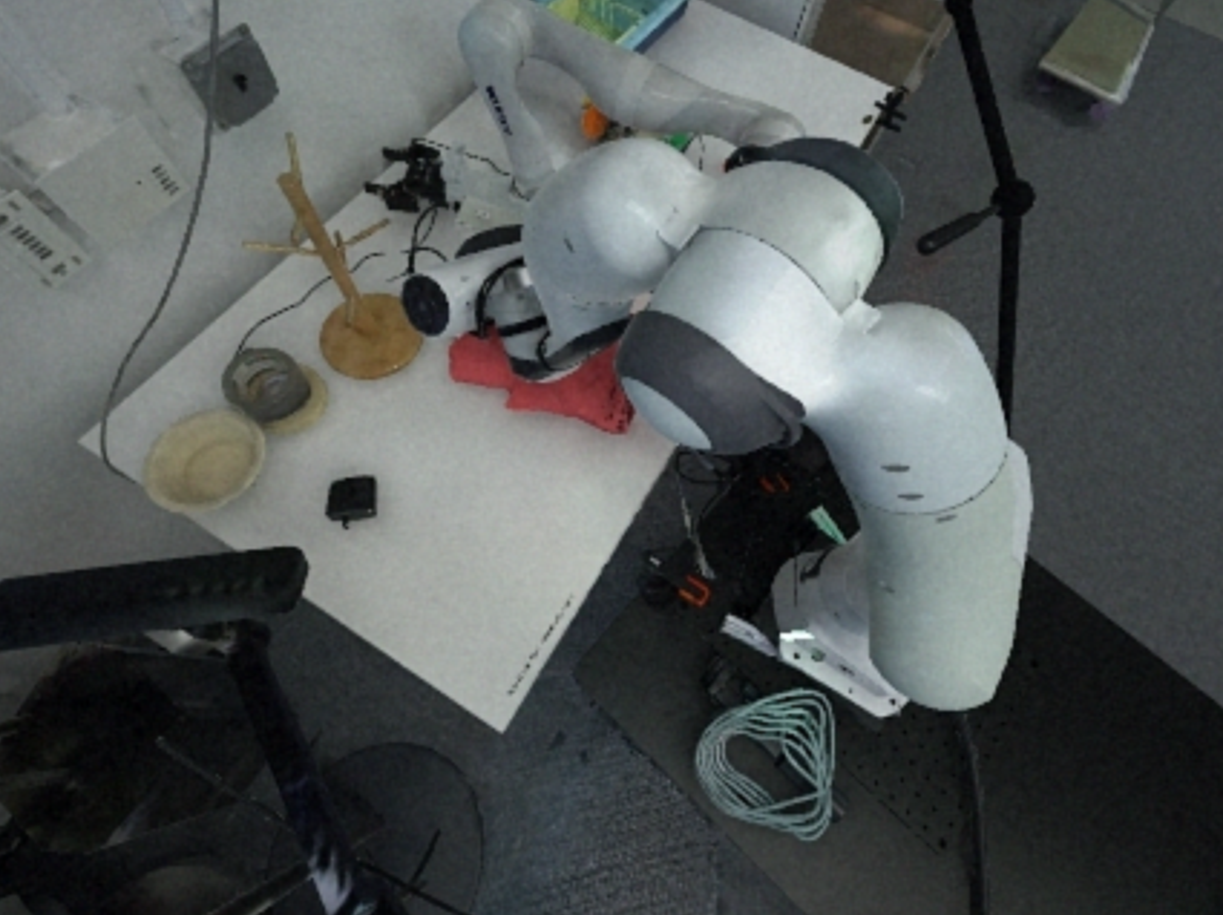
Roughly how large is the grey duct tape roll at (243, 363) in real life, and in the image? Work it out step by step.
Actual span ≈ 11.5 cm
Edges: (238, 356), (295, 413)
Span in the image = √((295 - 238)² + (413 - 356)²) = 81 px
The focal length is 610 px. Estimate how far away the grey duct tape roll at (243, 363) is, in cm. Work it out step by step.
Depth = focal length × actual span / span in the image = 610 × 11.5 / 81 = 86.6 cm
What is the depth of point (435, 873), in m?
1.28
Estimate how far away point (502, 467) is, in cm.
95.3
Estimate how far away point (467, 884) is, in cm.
128.2
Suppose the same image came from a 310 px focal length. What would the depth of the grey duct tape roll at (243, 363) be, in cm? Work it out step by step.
Depth = focal length × actual span / span in the image = 310 × 11.5 / 81 = 44.0 cm
